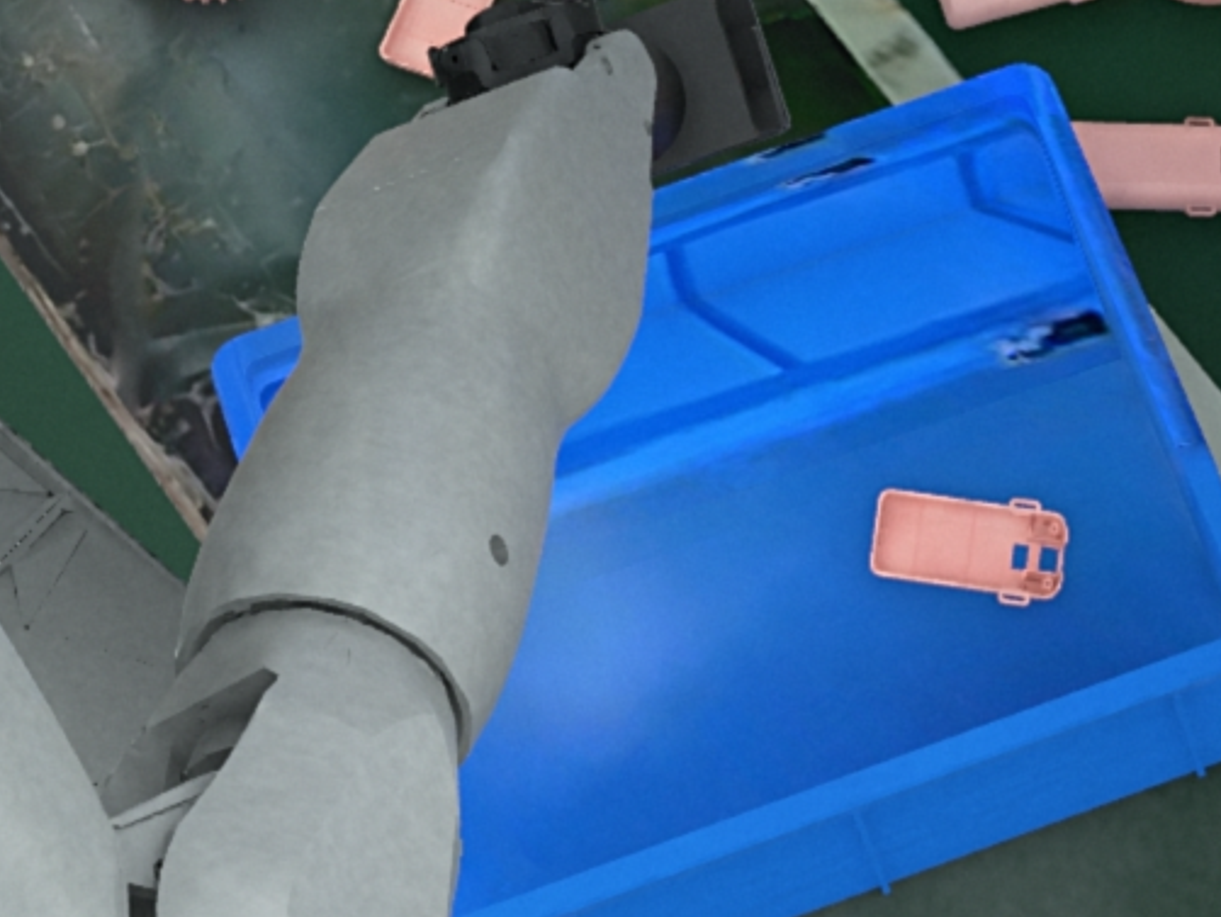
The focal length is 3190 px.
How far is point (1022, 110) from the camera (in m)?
1.487
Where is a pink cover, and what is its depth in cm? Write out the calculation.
Position in the image: (932, 526)
Edges: (964, 588), (975, 501)
Size in pixels = √((975 − 964)² + (588 − 501)²) = 88 px
Real size ≈ 4.1 cm
Depth = focal length × real size / size in pixels = 3190 × 4.1 / 88 = 148.6 cm
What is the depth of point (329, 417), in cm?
100.8
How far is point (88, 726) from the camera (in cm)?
199.4
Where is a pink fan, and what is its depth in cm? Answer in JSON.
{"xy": [1144, 176], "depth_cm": 155.1}
